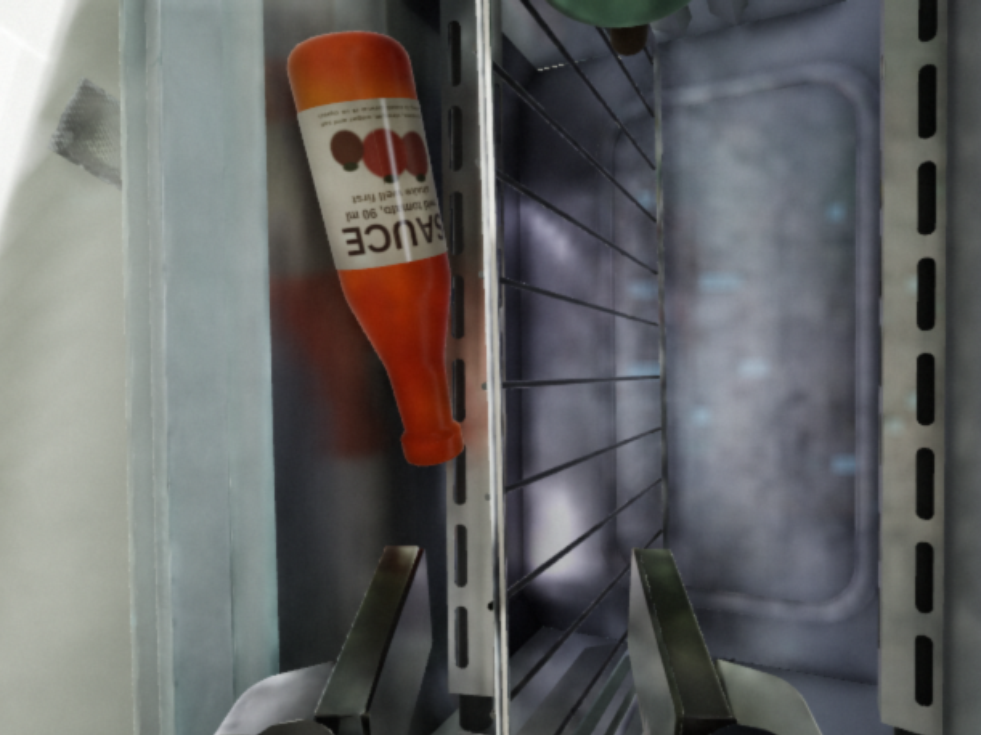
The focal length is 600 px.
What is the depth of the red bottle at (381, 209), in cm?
14.5
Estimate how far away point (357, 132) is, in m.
0.136
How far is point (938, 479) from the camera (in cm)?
15.9
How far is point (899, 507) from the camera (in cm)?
16.5
